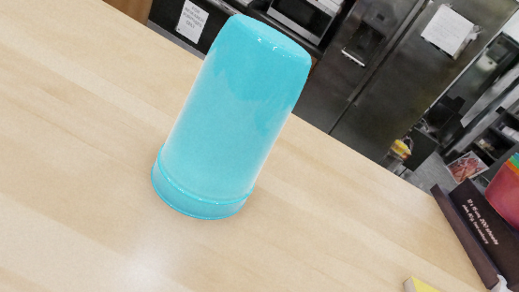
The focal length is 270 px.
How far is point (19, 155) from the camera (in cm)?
14.8
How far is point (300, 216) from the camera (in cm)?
22.8
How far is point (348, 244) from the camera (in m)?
0.231
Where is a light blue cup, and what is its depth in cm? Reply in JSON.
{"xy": [230, 83], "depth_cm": 13.6}
